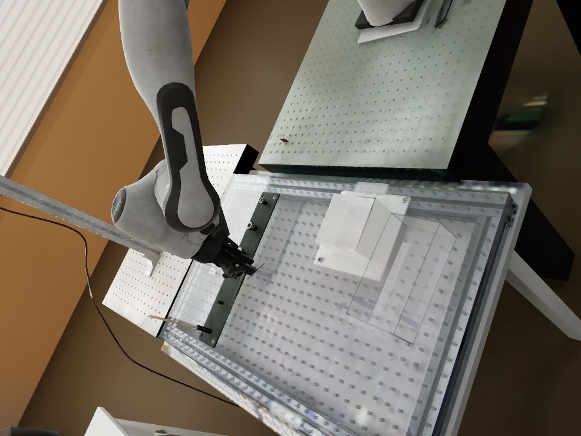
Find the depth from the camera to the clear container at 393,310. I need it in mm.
797
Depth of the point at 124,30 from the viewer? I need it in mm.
718
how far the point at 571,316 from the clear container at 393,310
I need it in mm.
644
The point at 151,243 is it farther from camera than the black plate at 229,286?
No
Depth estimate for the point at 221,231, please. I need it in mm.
918
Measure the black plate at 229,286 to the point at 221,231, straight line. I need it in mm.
251
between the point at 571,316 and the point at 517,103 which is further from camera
point at 517,103
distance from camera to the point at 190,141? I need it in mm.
760
